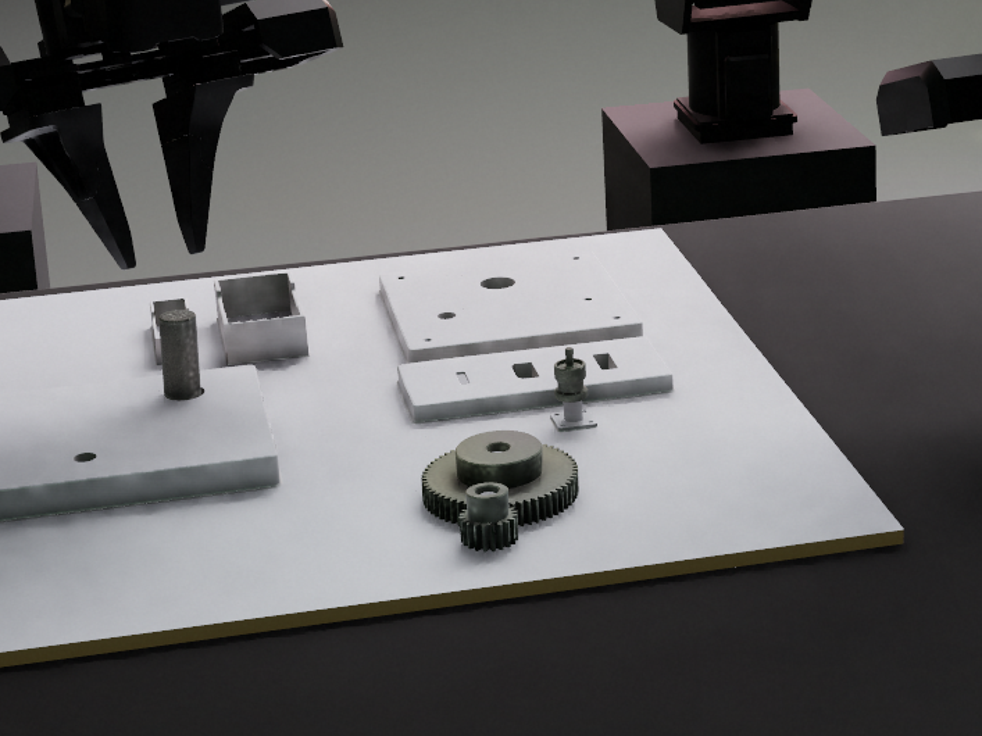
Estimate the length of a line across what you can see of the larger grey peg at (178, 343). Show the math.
Actual size ≈ 3.9 cm
Endpoints: (176, 309), (183, 399)
Apparent size = sqrt((183 - 176)^2 + (399 - 309)^2) = 90 px
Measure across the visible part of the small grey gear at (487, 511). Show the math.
Actual size ≈ 2.6 cm
Endpoints: (485, 483), (491, 549)
Apparent size = sqrt((491 - 485)^2 + (549 - 483)^2) = 66 px
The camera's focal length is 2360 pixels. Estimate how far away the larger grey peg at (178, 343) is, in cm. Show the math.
Distance from the camera = focal length * actual size / apparent size = 2360 * 3.9 / 90 = 102.3 cm
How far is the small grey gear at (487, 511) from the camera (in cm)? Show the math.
Distance from the camera = focal length * actual size / apparent size = 2360 * 2.6 / 66 = 93.0 cm
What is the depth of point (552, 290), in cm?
115.2
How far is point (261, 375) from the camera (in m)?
1.086
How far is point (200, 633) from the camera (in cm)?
85.5
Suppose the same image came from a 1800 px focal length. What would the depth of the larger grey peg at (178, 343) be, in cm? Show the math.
Distance from the camera = focal length * actual size / apparent size = 1800 * 3.9 / 90 = 78.0 cm
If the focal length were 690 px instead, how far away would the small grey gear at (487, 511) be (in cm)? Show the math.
Distance from the camera = focal length * actual size / apparent size = 690 * 2.6 / 66 = 27.2 cm
